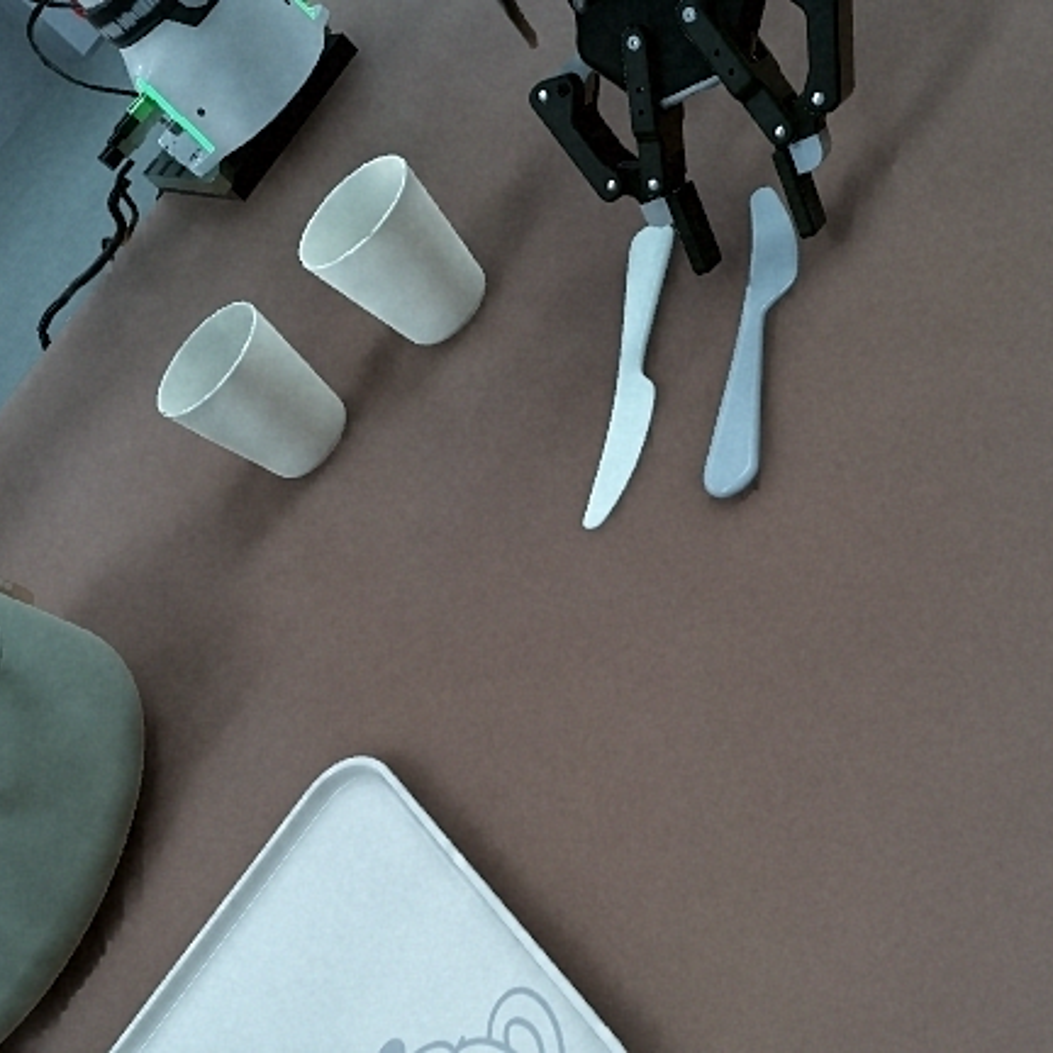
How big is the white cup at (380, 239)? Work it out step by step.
Physical size ≈ 10.6 cm
Edges: (331, 190), (465, 324)
Apparent size = √((465 − 331)² + (324 − 190)²) = 190 px
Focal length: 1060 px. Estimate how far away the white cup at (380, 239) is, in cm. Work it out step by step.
Distance = focal length × physical size ÷ apparent size = 1060 × 10.6 ÷ 190 = 59.1 cm
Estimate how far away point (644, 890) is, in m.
0.35
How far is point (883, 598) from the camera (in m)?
0.35
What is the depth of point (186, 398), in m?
0.61
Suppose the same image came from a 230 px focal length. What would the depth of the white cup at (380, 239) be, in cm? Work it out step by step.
Distance = focal length × physical size ÷ apparent size = 230 × 10.6 ÷ 190 = 12.8 cm
